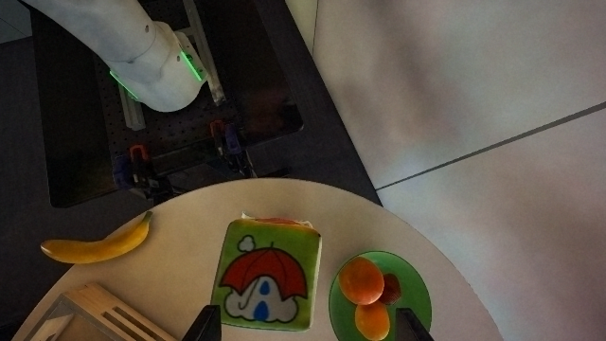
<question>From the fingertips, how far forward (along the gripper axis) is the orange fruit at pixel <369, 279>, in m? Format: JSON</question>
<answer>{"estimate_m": 0.188}</answer>
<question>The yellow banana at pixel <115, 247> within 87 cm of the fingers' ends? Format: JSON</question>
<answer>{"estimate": true}</answer>
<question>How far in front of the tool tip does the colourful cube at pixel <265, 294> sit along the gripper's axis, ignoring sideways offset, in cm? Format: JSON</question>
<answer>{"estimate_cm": 4.2}</answer>
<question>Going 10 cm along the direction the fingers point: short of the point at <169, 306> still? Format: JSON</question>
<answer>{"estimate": true}</answer>
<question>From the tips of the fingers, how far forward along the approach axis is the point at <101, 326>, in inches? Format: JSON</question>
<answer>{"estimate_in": 7.1}</answer>
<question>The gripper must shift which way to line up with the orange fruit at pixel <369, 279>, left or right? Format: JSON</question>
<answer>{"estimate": "right"}</answer>
